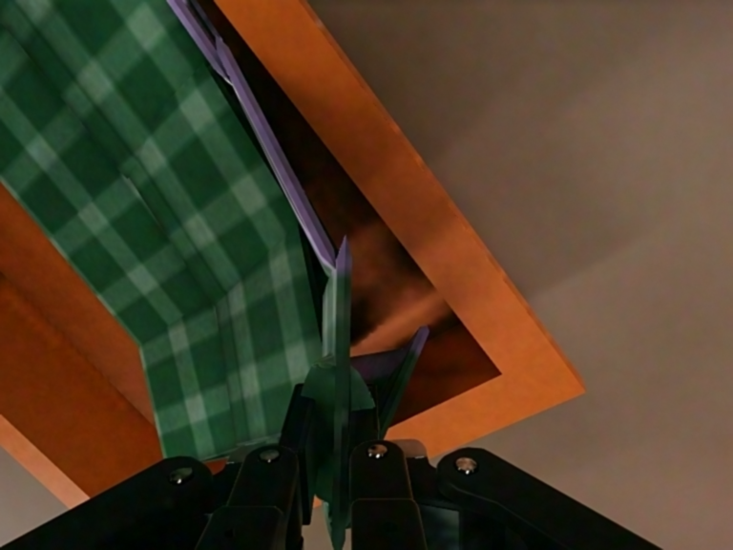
Distance of point column 238, row 16 from the lens? No need to be exact. Tell me briefly.
=> 17 centimeters.
If I'm looking through this camera, how far away is point column 500, row 93? No need to be exact. Tell me briefly.
=> Roughly 22 centimeters.
Is the camera more than 50 centimeters away from point column 49, row 2?
=> no
How far off is point column 6, row 328 from whoever took this picture? No need to be exact. Tell me briefly.
=> Point column 6, row 328 sits about 31 centimeters away.
What distance separates point column 500, row 93 from point column 238, row 16? No need to be exact. Tell me briefly.
=> About 11 centimeters.
